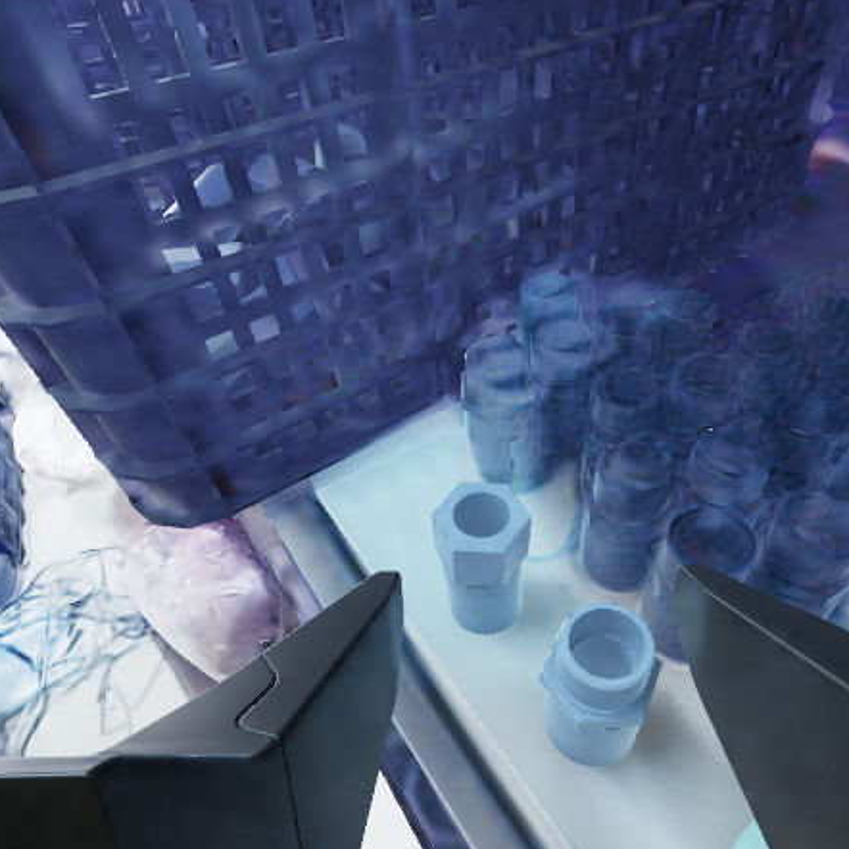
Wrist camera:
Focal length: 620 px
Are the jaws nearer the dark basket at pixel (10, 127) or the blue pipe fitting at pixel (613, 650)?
the blue pipe fitting

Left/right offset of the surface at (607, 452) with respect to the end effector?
3.4 cm right

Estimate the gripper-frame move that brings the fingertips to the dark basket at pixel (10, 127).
13.3 cm left, 8.8 cm up, 9.0 cm forward

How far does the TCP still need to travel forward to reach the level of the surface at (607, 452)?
approximately 10.6 cm

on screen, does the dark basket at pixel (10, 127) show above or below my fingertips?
above

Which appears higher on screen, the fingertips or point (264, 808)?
the fingertips

